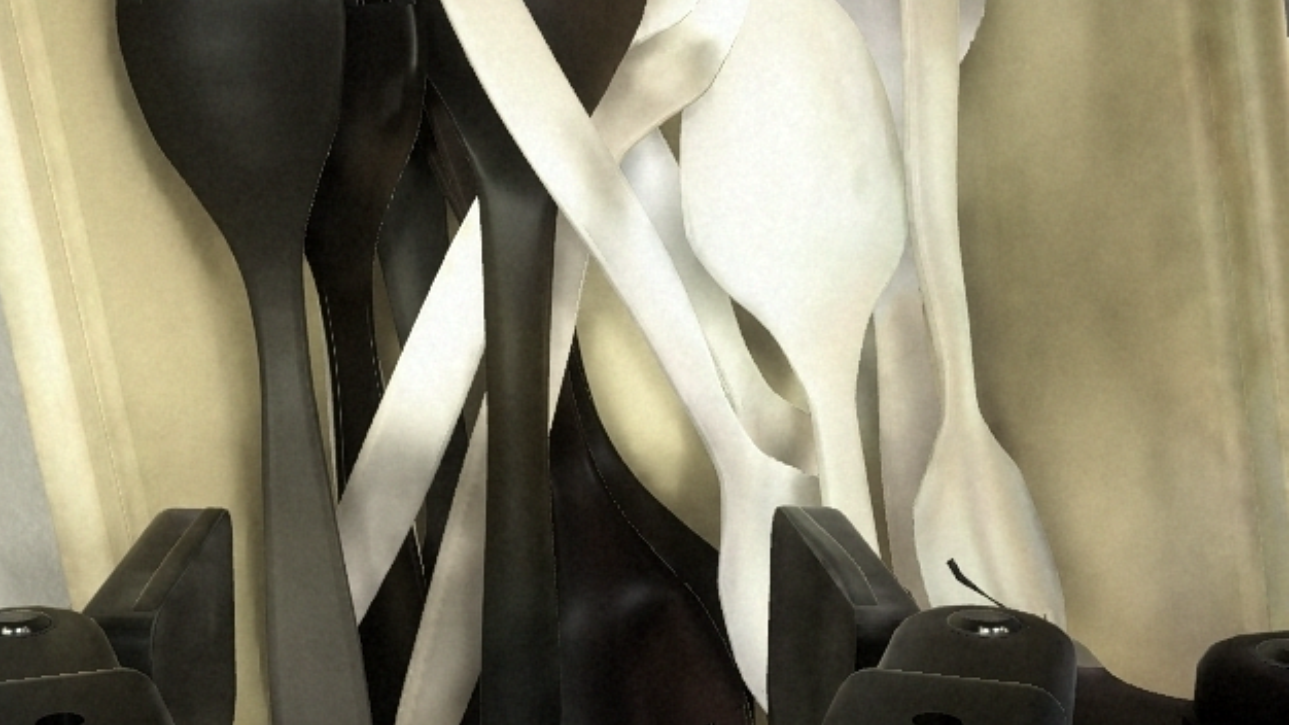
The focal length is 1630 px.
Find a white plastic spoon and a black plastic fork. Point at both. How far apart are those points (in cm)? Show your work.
White plastic spoon: at (775, 108), depth ≈ 21.9 cm
Black plastic fork: at (276, 99), depth ≈ 20.1 cm
Difference across the image ≈ 6.4 cm
Depth difference = 21.9 - 20.1 = 1.8 cm
Total distance = √(difference across the image² + depth difference²) = √(6.4² + 1.8²) = 6.6 cm
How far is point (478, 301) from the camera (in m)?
0.218
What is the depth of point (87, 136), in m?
0.199
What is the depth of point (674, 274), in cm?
21.0
